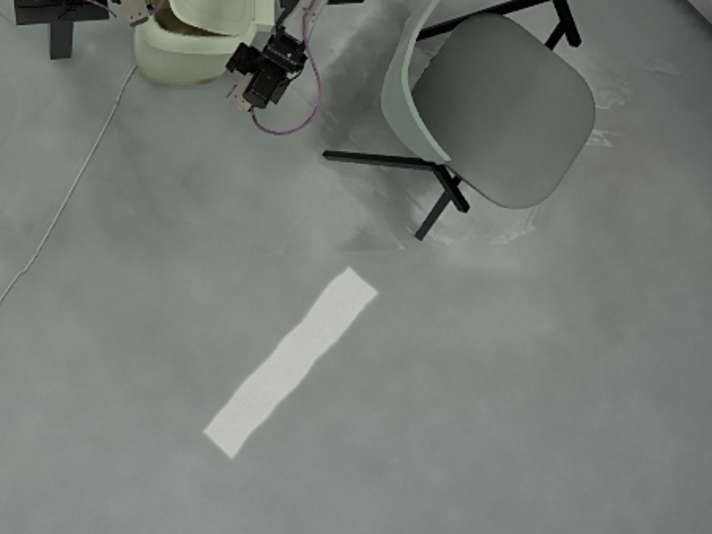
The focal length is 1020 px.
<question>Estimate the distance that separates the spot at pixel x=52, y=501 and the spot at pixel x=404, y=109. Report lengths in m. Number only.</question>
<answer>1.30</answer>
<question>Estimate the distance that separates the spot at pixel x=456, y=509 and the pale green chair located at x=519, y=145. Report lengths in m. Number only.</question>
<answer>1.02</answer>
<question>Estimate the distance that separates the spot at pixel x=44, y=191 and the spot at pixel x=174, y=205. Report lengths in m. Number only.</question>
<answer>0.34</answer>
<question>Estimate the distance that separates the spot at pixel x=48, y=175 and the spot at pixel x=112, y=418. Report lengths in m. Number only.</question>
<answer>0.65</answer>
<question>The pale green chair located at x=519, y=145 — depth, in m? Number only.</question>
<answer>2.50</answer>
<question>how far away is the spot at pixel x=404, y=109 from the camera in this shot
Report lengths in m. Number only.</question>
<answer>2.22</answer>
